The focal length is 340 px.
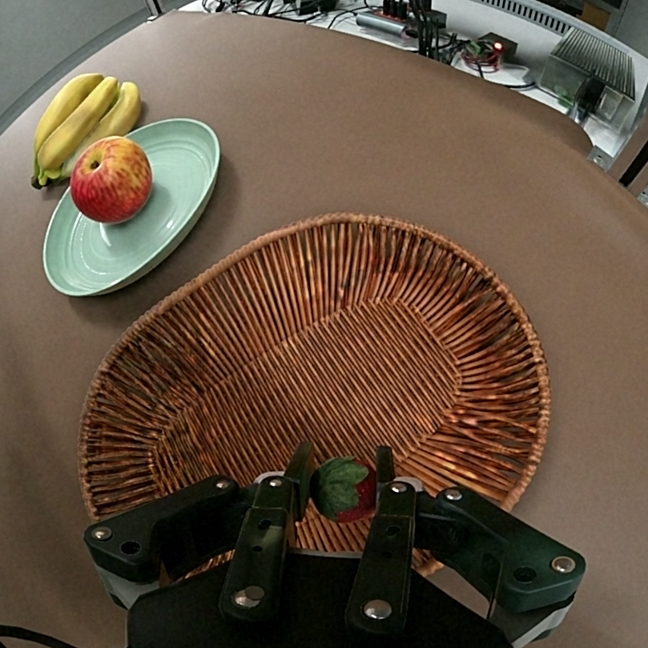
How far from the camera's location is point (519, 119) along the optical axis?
25.1 cm

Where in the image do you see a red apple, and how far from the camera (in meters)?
(95, 191), 0.201 meters

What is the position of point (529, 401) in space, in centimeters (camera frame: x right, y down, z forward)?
(10.6, 4.2, 14.9)

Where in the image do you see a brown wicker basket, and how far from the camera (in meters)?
[352, 398], 0.183 meters

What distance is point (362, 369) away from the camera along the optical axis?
187 mm

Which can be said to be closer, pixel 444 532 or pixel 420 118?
pixel 444 532

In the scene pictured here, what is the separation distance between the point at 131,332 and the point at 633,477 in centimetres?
33.9

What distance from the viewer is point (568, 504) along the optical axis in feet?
0.481

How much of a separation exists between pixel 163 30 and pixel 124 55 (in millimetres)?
114

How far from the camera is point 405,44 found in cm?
35.2

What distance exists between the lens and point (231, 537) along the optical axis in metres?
0.102

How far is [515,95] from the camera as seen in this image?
10.28 inches

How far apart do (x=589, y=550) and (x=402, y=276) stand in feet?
0.737

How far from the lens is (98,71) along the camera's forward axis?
1.585 ft

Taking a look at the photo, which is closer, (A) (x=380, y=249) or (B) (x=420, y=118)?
(A) (x=380, y=249)

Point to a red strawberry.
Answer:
(341, 500)

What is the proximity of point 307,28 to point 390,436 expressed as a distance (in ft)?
1.859

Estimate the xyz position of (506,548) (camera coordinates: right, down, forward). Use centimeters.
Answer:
(4.6, 6.0, 6.5)

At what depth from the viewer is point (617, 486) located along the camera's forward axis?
141 millimetres

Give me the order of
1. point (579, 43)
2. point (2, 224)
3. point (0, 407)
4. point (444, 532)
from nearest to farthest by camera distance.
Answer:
point (444, 532)
point (0, 407)
point (579, 43)
point (2, 224)
